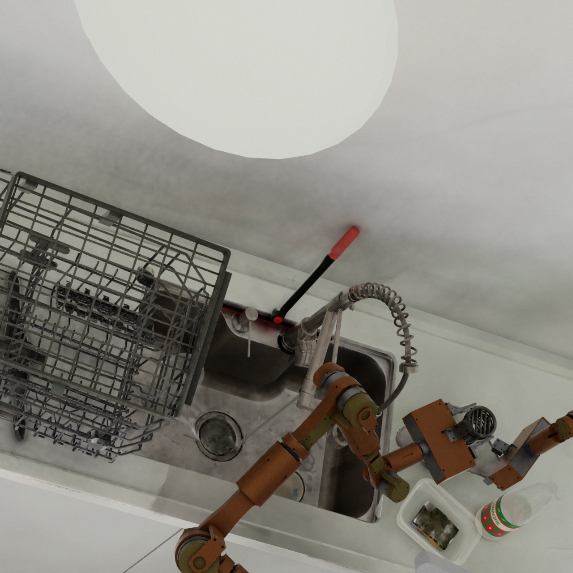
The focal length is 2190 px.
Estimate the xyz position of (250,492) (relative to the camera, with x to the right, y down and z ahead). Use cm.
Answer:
(-6.7, 38.8, 411.4)

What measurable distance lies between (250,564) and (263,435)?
29.0 centimetres

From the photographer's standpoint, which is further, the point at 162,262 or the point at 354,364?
the point at 354,364

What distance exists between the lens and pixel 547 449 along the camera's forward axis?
14.886 feet

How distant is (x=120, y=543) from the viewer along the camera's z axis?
4.785 m

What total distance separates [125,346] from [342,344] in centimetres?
56.8

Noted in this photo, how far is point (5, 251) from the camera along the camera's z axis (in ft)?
13.365

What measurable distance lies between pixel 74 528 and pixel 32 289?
0.836 m

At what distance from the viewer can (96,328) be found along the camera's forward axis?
4.475 m

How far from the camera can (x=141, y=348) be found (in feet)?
14.762

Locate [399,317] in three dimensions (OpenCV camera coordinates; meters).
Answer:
(0.222, 0.060, 4.284)

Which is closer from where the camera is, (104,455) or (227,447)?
(104,455)

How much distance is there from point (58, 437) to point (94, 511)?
360 mm

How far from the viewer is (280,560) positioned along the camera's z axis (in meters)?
4.753

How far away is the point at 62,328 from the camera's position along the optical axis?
4.094 meters

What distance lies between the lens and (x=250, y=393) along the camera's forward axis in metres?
4.907

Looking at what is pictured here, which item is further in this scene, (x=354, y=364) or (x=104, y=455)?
(x=354, y=364)
